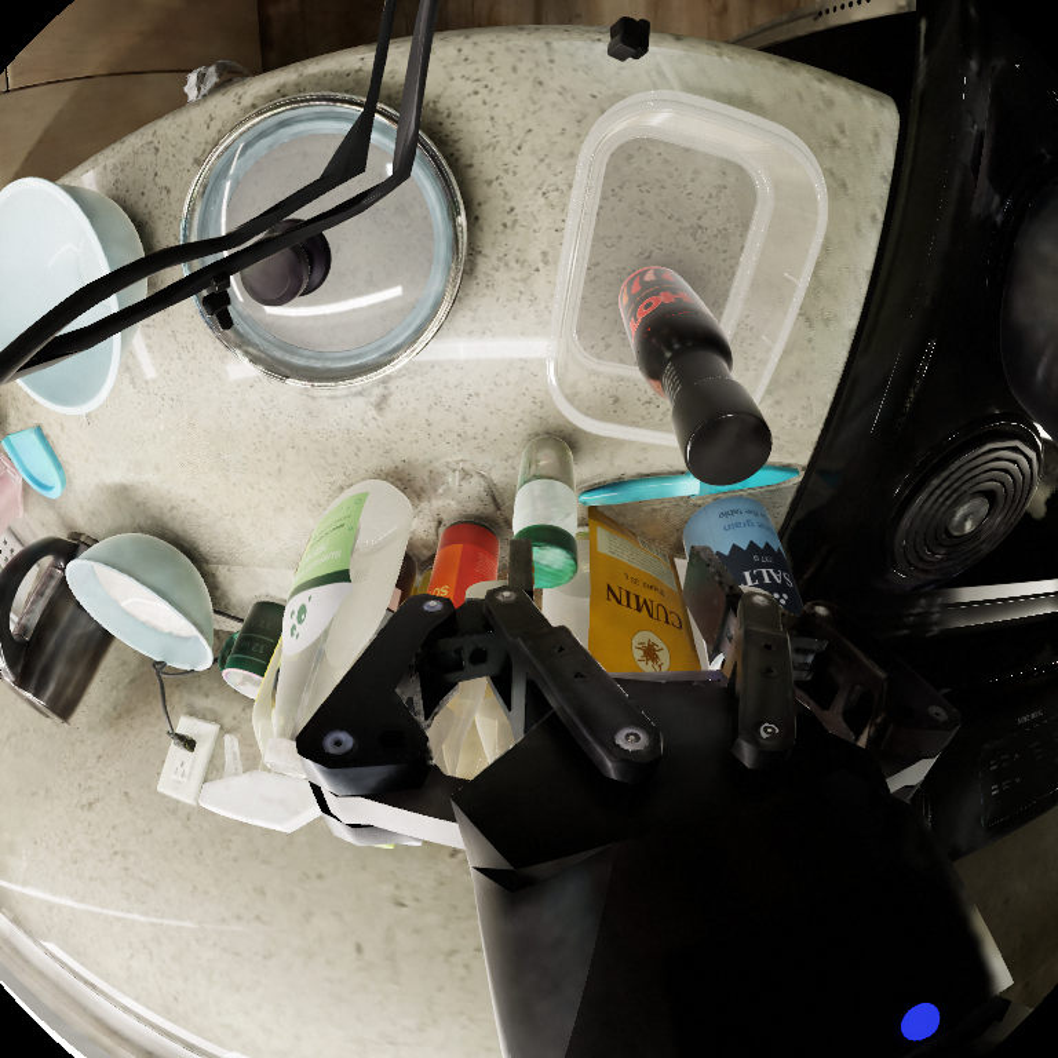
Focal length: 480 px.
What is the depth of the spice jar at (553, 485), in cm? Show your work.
Physical size ~ 3.8 cm
Opposite edges: (518, 484), (575, 487)
Size in pixels = sqrt((575 - 518)**2 + (487 - 484)**2) = 57 px
Distance from the camera = focal length * physical size / size in pixels = 480 * 3.8 / 57 = 32.0 cm
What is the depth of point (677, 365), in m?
0.186
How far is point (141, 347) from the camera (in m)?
0.290
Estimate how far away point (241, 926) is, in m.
0.328
